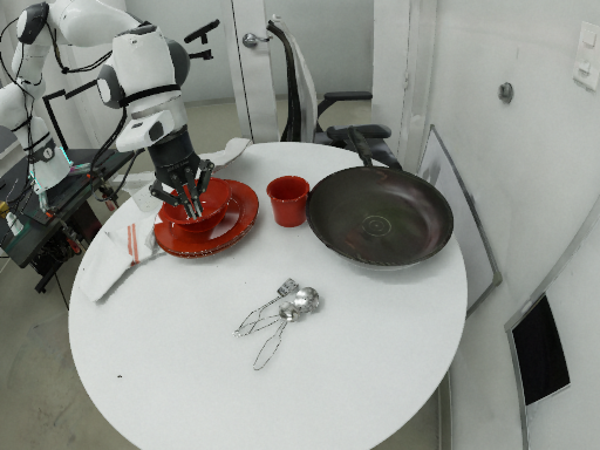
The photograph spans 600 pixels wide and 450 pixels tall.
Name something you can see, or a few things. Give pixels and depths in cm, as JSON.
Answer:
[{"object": "black frying pan", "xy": [396, 216], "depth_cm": 63.4}, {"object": "white towel", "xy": [99, 273], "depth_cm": 53.6}, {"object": "red mug", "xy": [286, 198], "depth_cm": 67.4}, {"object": "small steel ladle", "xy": [290, 309], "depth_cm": 47.4}]

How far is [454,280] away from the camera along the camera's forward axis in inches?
19.69

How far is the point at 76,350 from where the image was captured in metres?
0.416

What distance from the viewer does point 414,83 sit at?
1.368 m

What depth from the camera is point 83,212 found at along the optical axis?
82.7cm

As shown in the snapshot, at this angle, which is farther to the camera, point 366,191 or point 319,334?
point 366,191

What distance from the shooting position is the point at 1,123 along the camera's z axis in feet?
1.598

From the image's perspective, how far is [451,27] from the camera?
3.038ft

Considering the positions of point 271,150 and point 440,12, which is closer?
point 271,150

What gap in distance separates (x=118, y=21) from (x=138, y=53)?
241 mm

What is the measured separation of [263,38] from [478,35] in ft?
3.536

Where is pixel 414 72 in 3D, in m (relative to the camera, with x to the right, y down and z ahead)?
(0.616, -0.825, 1.322)

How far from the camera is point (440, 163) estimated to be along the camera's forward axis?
1.217 meters

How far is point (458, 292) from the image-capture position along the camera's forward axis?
1.574ft

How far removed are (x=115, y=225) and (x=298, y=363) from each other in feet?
2.014

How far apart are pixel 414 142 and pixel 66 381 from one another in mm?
2399

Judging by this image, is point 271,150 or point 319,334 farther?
point 271,150

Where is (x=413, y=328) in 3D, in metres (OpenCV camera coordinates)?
(0.191, 0.175, 0.440)
